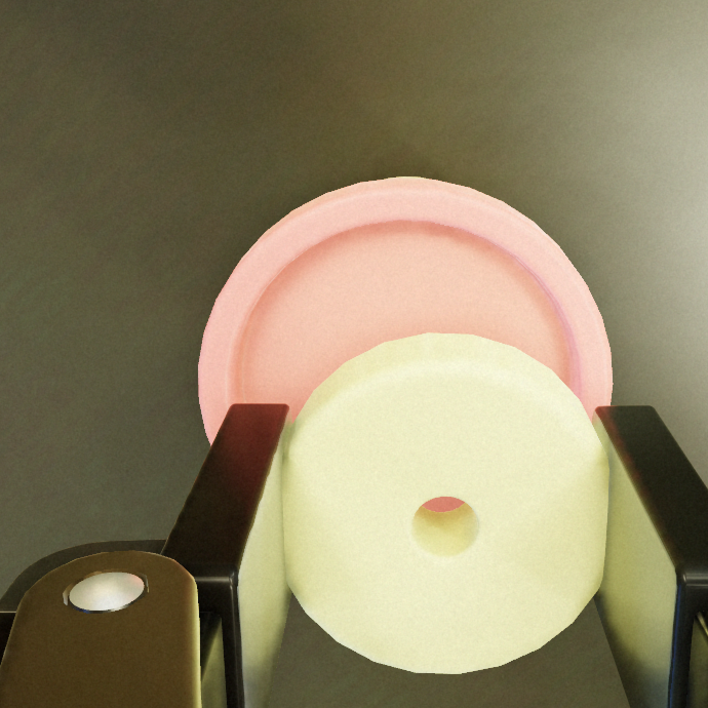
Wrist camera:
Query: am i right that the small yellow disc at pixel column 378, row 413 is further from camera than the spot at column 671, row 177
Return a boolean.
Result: false
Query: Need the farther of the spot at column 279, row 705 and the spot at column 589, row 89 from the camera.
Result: spot at column 279, row 705
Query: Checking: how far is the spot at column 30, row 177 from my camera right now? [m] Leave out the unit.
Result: 0.181
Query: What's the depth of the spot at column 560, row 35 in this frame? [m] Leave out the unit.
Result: 0.169
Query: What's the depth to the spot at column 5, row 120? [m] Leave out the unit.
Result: 0.178
